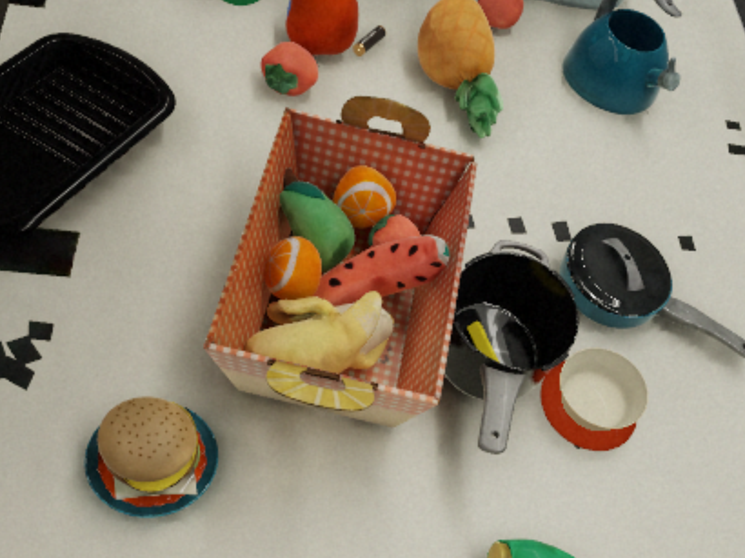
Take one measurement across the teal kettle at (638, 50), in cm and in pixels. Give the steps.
Physical span ≈ 12.7 cm
Edges: (594, 20), (681, 79)
Span in pixels = √((681 − 594)² + (79 − 20)²) = 105 px
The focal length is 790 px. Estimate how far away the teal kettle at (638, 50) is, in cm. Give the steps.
Distance = focal length × physical span ÷ span in pixels = 790 × 12.7 ÷ 105 = 95.6 cm
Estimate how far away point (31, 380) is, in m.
0.64
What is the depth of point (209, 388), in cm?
66.7
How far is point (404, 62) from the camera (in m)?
0.91
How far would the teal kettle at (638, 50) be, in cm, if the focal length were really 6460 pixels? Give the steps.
Distance = focal length × physical span ÷ span in pixels = 6460 × 12.7 ÷ 105 = 781.4 cm
